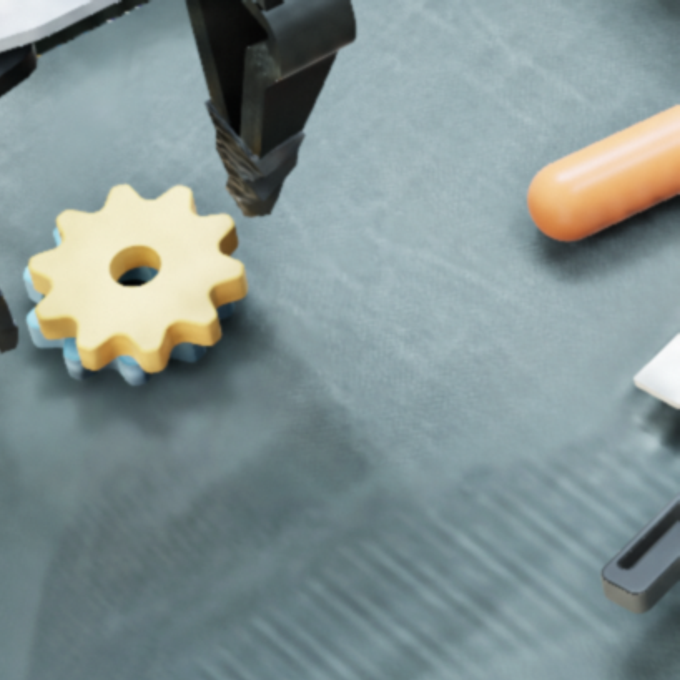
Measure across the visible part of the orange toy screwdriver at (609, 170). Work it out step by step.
Physical size ~ 2.0 cm
Edges: (596, 142), (630, 215)
Size in the image = sqrt((630 - 596)**2 + (215 - 142)**2) = 81 px
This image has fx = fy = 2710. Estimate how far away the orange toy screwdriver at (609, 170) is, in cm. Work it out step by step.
Distance = focal length * physical size / size in the image = 2710 * 2.0 / 81 = 66.9 cm
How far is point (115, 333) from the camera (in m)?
0.65
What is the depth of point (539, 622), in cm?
60.6
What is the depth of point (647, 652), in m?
0.60
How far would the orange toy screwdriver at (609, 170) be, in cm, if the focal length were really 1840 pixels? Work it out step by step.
Distance = focal length * physical size / size in the image = 1840 * 2.0 / 81 = 45.4 cm
